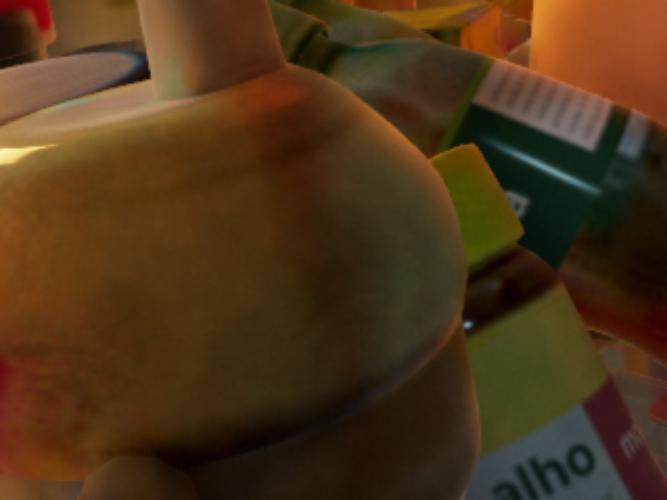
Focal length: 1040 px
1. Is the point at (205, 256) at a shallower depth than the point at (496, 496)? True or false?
true
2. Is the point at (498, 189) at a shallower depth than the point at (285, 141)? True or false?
false
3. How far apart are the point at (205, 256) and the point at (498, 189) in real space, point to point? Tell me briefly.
Around 11.1 centimetres.
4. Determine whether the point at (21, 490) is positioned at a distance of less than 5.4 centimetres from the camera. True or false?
false
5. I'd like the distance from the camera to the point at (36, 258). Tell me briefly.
About 11.1 centimetres from the camera.
